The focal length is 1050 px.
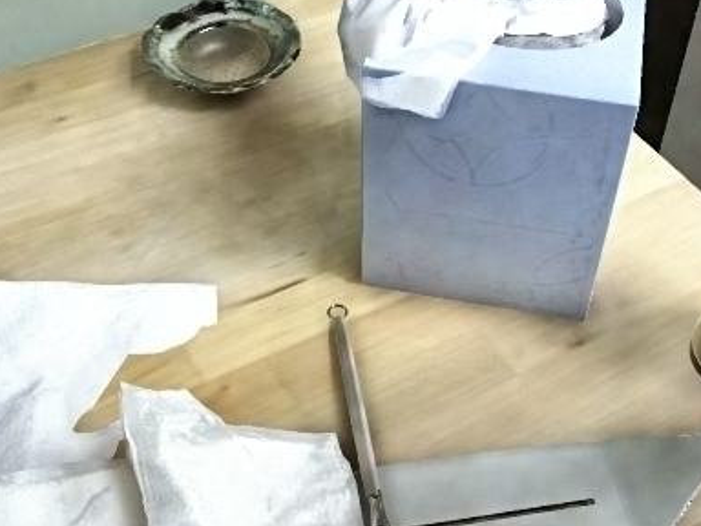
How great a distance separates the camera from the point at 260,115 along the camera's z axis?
0.609 metres

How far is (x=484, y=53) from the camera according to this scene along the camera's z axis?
16.79 inches

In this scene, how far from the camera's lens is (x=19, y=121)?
606 millimetres

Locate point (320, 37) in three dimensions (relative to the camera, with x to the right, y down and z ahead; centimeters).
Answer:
(-1.9, -14.1, 66.2)

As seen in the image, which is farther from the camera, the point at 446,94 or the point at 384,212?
the point at 384,212

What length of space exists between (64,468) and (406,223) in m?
0.181

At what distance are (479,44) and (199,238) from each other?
187 millimetres

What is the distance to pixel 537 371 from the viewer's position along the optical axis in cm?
48.1

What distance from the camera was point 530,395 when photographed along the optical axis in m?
0.471

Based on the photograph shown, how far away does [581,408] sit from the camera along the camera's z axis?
0.466m

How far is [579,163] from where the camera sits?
431mm

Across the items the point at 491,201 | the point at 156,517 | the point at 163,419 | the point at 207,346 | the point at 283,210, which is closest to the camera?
the point at 156,517

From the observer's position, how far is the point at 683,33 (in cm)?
96.7

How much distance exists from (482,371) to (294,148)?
0.182m

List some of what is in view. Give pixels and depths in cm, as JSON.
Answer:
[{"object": "small dish", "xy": [241, 26], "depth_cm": 64.2}, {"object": "light blue tissue box", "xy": [428, 229], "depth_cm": 47.9}, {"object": "small whisk", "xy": [367, 455], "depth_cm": 43.7}]

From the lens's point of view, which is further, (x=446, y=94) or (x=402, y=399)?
(x=402, y=399)

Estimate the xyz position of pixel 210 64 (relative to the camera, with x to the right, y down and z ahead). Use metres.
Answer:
(-0.084, -0.119, 0.640)

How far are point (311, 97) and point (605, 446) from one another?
0.281 m
